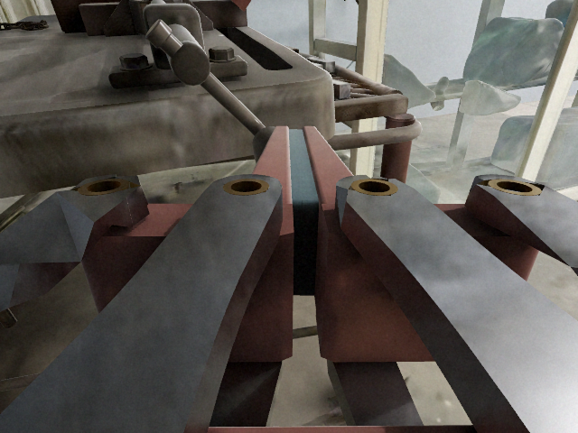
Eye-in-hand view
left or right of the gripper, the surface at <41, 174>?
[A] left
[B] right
[A] left

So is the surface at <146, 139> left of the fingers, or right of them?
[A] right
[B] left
[B] left

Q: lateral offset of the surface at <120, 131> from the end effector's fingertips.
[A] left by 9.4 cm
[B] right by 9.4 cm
[A] left by 9.4 cm

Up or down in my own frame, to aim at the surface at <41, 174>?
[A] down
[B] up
[A] down

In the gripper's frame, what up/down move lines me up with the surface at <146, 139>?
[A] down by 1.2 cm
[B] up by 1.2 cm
[A] down by 1.2 cm

